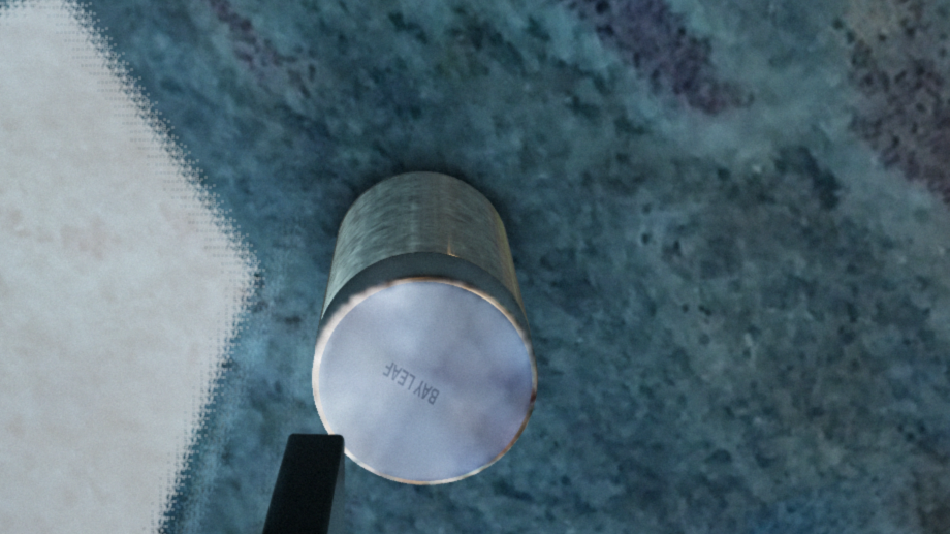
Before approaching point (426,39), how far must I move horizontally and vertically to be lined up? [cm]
Needs 2.9 cm to the left and 4.1 cm up to point at point (426,39).
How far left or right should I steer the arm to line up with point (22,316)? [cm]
Looks like 13.8 cm to the left.
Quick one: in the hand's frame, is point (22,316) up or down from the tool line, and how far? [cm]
For the arm to point straight at point (22,316), its up/down shift in the gripper's frame is 3.3 cm down.
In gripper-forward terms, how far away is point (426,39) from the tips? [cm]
Close to 16.4 cm.
